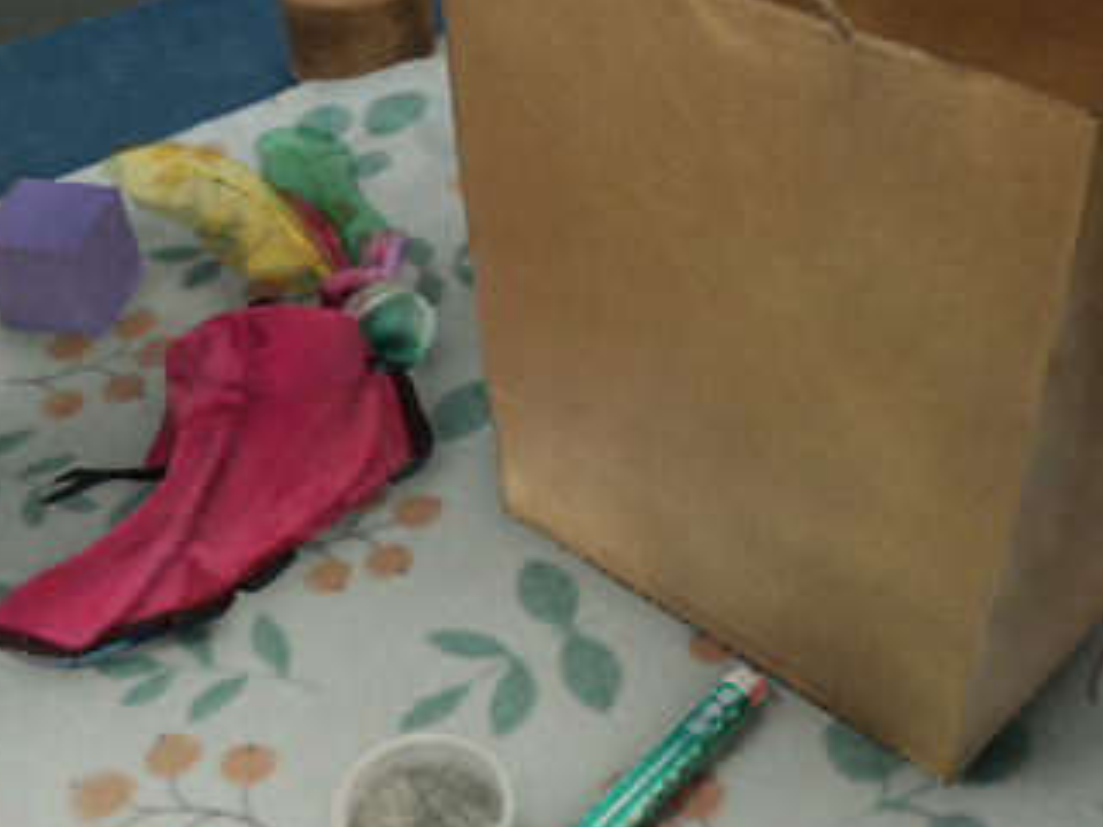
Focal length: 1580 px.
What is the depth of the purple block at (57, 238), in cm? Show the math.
Real size ≈ 7.0 cm
Edges: (50, 333), (62, 182)
Apparent size = √((62 - 50)² + (333 - 182)²) = 151 px
Depth = focal length × real size / apparent size = 1580 × 7.0 / 151 = 73.2 cm
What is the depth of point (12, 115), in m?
0.88
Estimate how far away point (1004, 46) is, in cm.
46.6
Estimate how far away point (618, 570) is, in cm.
60.5
